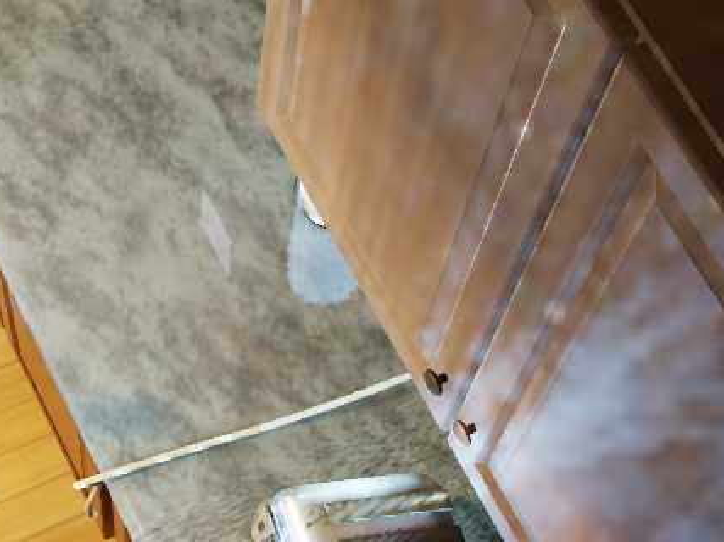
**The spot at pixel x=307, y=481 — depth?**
~239 cm.

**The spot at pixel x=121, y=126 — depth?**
~259 cm.

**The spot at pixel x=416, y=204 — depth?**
~166 cm.

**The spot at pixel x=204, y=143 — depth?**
~259 cm.

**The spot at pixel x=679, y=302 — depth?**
~124 cm.

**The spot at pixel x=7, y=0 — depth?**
~266 cm.

